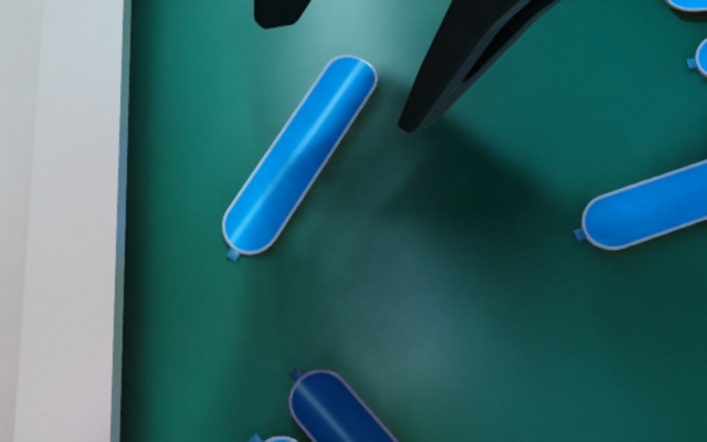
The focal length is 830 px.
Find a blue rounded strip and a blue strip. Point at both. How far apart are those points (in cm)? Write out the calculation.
Blue rounded strip: at (621, 228), depth ≈ 20.6 cm
Blue strip: at (315, 118), depth ≈ 21.5 cm
Difference in the image plane ≈ 8.1 cm
Depth difference = 21.5 - 20.6 = 0.9 cm
Distance = √(difference in the image plane² + depth difference²) = √(8.1² + 0.9²) = 8.1 cm
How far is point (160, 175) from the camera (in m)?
0.210
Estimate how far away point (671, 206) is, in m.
0.208
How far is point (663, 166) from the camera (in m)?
0.213
